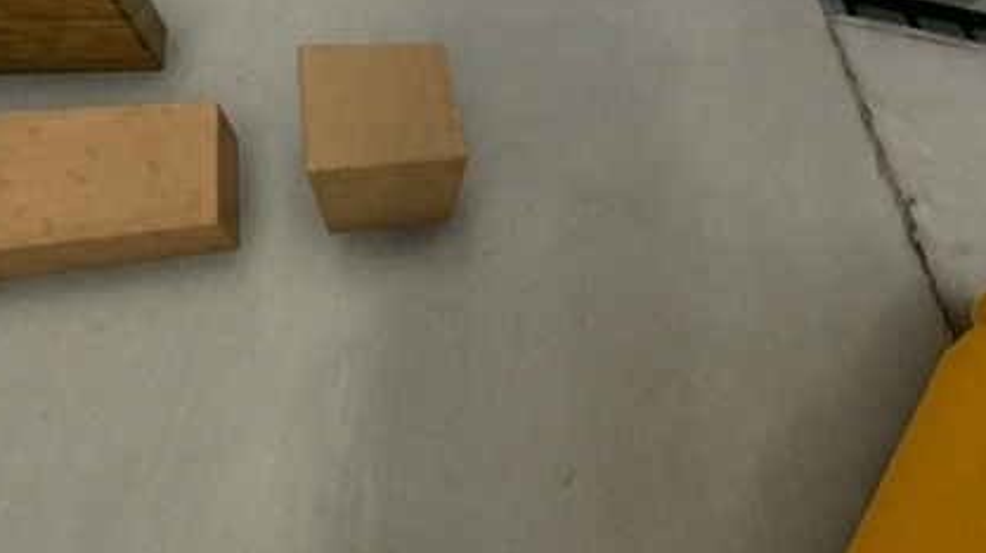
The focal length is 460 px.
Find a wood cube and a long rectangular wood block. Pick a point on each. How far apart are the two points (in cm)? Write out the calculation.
Wood cube: at (405, 131), depth ≈ 8.9 cm
Long rectangular wood block: at (166, 187), depth ≈ 9.0 cm
Offset in the image plane ≈ 4.8 cm
Depth offset = 9.0 - 8.9 = 0.1 cm
Total distance = √(offset in the image plane² + depth offset²) = √(4.8² + 0.1²) = 4.8 cm
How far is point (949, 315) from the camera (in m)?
0.133
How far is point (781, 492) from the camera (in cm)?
10.5
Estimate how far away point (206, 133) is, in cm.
9.7
